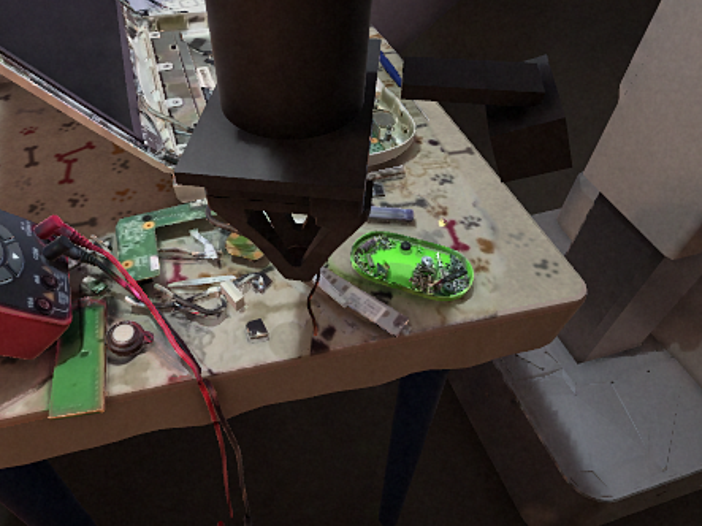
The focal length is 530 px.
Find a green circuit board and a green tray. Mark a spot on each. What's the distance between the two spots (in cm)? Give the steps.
Green circuit board: at (78, 371), depth ≈ 29.6 cm
Green tray: at (387, 254), depth ≈ 35.3 cm
Gap across the image ≈ 19.3 cm
Depth gap = 35.3 − 29.6 = 5.7 cm
Distance = √(gap across the image² + depth gap²) = √(19.3² + 5.7²) = 20.1 cm
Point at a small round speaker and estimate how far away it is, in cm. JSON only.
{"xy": [124, 341], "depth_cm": 30.4}
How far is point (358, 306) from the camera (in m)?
0.318
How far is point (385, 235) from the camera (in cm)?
36.1
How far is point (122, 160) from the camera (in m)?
0.426
